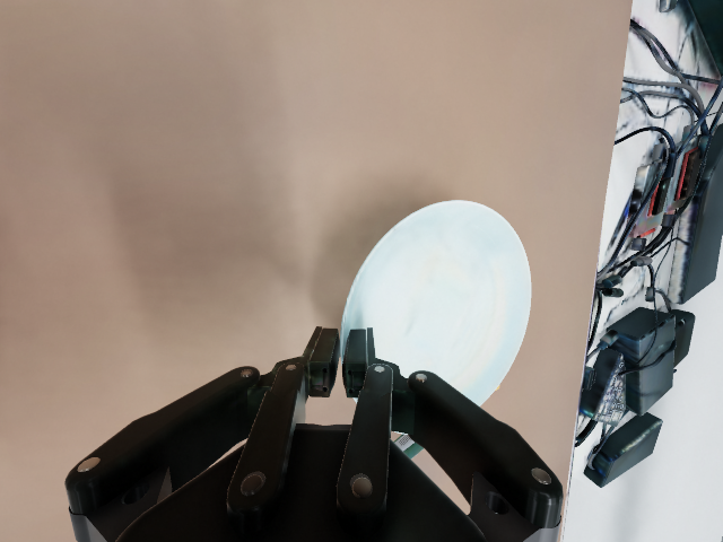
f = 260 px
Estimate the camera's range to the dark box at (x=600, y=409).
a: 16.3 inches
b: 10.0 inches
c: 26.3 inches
a

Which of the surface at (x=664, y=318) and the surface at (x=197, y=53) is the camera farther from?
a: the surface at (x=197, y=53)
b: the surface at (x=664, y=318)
b

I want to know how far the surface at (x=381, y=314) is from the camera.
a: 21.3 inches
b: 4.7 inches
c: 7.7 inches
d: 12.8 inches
c

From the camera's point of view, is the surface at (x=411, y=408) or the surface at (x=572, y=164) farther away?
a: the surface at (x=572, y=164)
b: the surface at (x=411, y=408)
a

